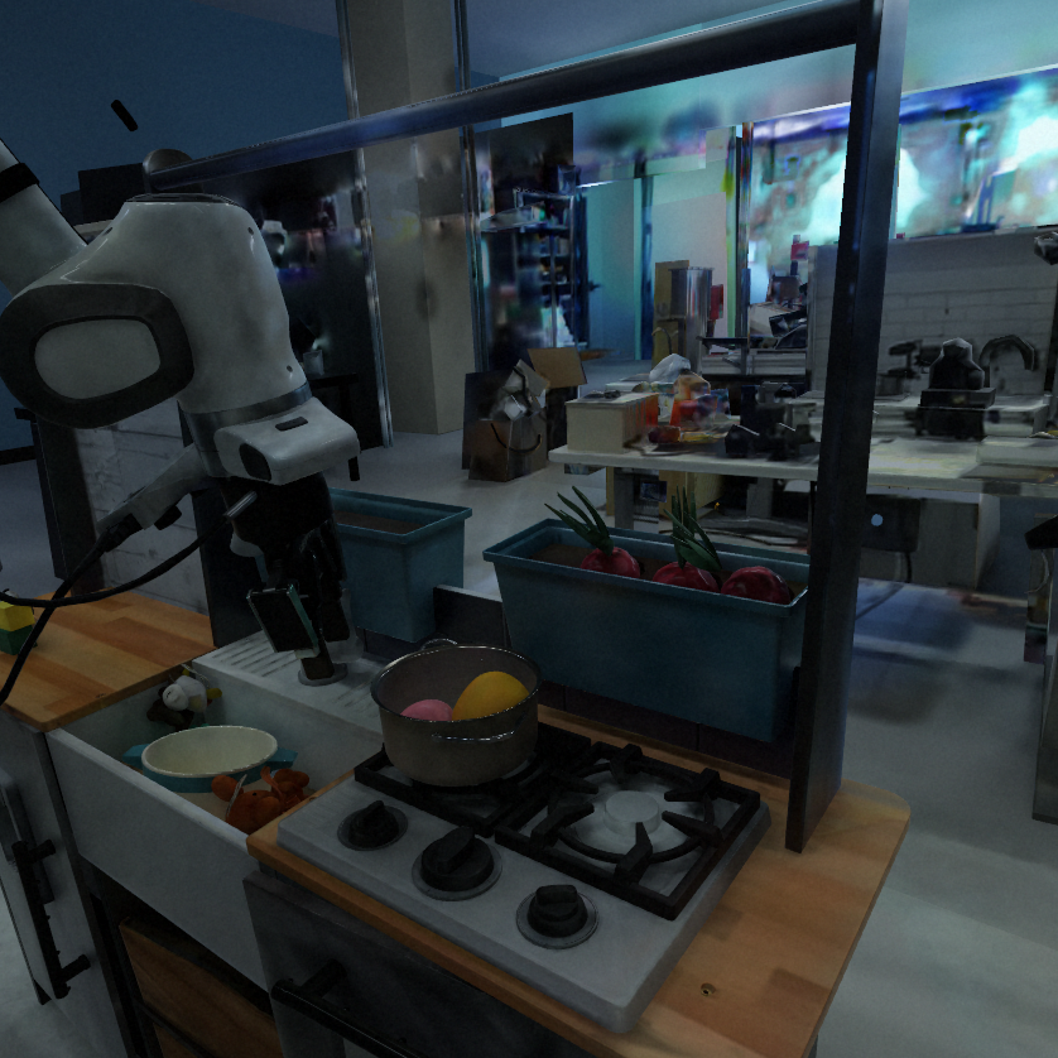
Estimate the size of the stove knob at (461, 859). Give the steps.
Real span ≈ 4.7 cm
Opposite edges: (425, 882), (486, 844)
Span in pixels = √((486 - 425)² + (882 - 844)²) = 72 px
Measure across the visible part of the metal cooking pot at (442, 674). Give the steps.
Real span ≈ 11.6 cm
Opposite edges: (379, 707), (537, 720)
Span in pixels = √((537 - 379)² + (720 - 707)²) = 159 px
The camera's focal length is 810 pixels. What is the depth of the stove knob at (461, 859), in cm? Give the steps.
Distance from the camera = focal length × real span / span in pixels = 810 × 4.7 / 72 = 52.9 cm
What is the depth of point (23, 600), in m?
0.478
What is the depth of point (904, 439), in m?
1.793
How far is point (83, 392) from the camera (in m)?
0.485
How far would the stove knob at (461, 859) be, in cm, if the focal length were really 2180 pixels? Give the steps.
Distance from the camera = focal length × real span / span in pixels = 2180 × 4.7 / 72 = 142.3 cm
